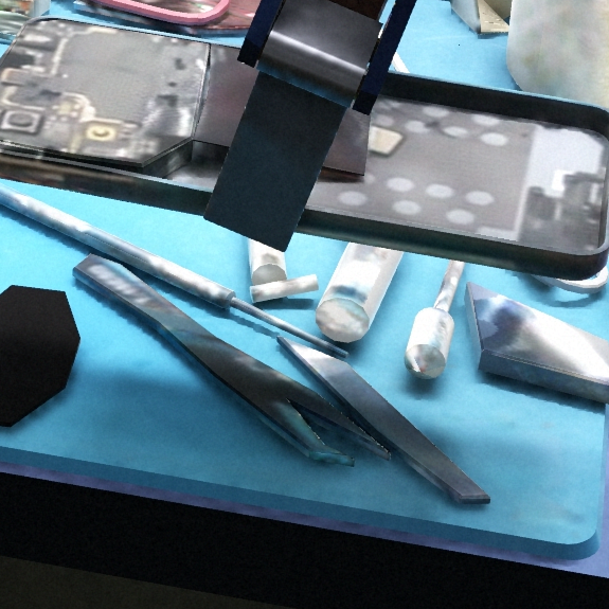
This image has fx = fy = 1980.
what depth is the tweezers @ (372, 418) at -> Around 545 millimetres
Check whether the spot at pixel (242, 286) lies at a greater depth than the spot at pixel (607, 221). True or false? -> True
What is the depth value of the grey angular slab @ (500, 327)? -> Around 578 millimetres
What's the z-distance of the spot at pixel (606, 429) from the camera? -> Around 560 millimetres
delta depth the spot at pixel (82, 251) vs the spot at pixel (603, 221)? -> Around 113 millimetres
What's the camera's distance to the spot at pixel (478, 122)? -> Around 539 millimetres
I'd like to know the distance between the tweezers @ (372, 418) and the grey angular slab @ (500, 327). -> Around 56 millimetres
